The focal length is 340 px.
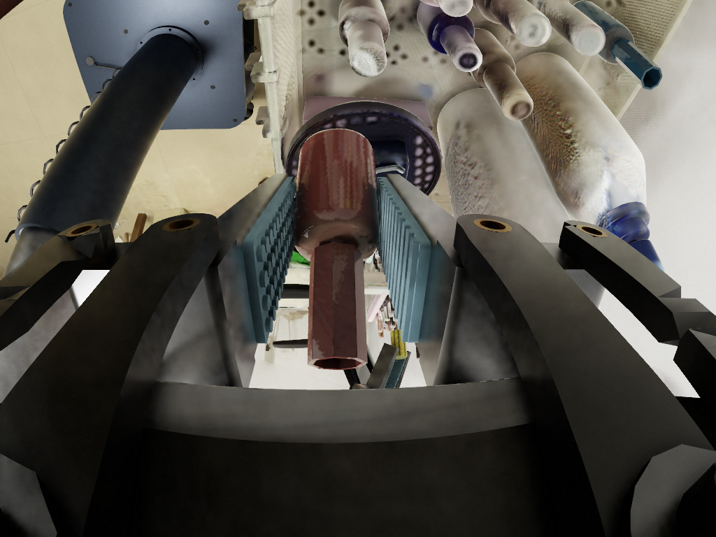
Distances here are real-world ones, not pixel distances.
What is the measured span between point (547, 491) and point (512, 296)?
0.018 meters

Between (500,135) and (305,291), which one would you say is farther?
(305,291)

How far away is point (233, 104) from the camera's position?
0.808m

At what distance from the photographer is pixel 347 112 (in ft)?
0.586

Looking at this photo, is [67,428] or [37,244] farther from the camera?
[37,244]

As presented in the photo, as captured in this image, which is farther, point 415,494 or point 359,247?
point 359,247

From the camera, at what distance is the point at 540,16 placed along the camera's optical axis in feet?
0.328

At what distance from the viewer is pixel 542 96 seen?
169 mm

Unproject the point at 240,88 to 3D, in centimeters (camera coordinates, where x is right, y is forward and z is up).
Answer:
(-30.4, 76.6, 46.4)

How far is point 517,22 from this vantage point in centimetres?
10.6

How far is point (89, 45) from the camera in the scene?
550mm

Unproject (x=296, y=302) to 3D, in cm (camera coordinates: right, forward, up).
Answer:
(-25.4, 140.7, -14.1)

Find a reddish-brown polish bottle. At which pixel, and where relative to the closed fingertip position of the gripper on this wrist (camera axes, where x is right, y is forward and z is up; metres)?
(334, 180), offset (0.000, -0.010, 0.007)

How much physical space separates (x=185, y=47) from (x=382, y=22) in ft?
2.399

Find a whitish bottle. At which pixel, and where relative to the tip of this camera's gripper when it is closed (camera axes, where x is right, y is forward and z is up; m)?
(573, 129), offset (0.122, 0.035, 0.054)

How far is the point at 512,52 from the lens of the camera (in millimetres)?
188

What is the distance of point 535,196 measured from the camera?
0.159 meters

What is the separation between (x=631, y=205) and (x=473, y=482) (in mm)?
171

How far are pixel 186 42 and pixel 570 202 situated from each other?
2.773 feet
